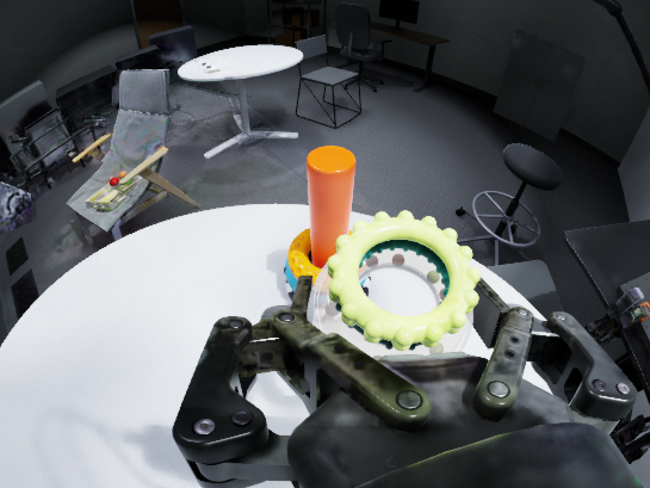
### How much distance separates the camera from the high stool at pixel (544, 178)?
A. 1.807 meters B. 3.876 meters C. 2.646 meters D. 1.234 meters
D.

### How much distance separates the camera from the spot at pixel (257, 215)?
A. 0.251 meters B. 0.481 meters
B.

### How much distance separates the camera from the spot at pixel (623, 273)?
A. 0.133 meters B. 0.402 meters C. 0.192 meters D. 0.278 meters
B.

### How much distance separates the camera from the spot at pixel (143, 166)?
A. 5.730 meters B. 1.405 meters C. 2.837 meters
B.

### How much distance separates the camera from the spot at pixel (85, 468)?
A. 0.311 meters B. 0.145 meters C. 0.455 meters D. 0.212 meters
D.

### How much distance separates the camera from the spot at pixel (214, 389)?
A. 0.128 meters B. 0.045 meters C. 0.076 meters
C.

